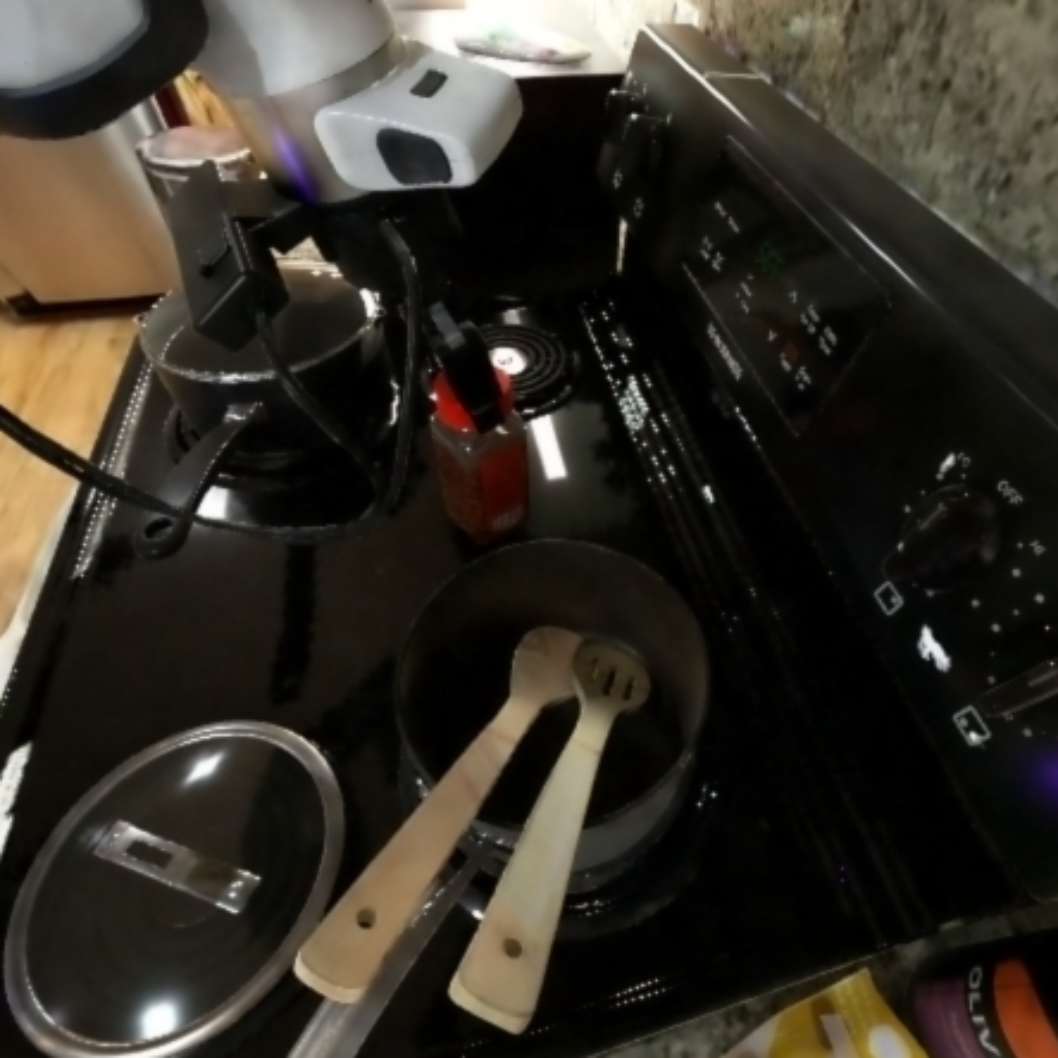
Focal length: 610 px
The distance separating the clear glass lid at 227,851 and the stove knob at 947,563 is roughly 42.5 cm.
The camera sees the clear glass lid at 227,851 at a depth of 35.8 cm.
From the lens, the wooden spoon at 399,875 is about 23.6 cm away.
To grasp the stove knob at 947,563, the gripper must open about 4.3 cm.
